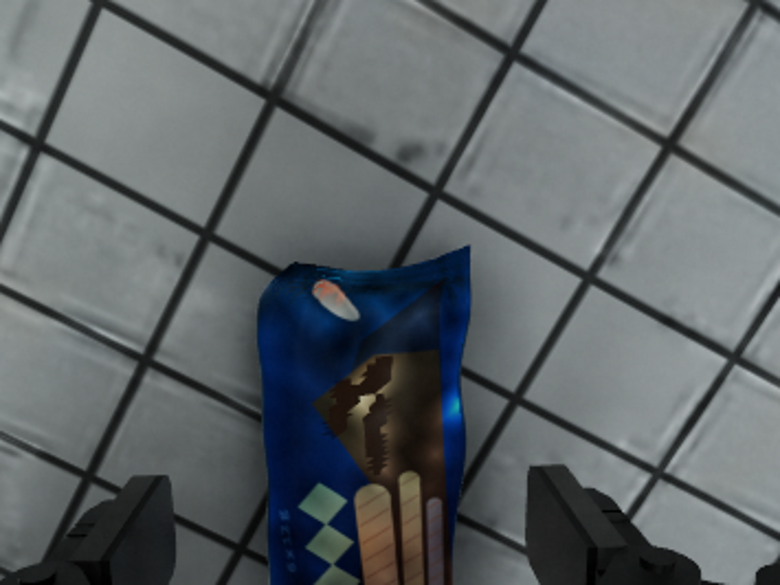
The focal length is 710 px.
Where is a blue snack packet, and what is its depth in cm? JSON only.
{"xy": [379, 385], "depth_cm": 17.0}
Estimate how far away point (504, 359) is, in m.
0.190
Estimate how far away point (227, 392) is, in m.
0.190
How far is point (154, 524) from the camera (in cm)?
13.5
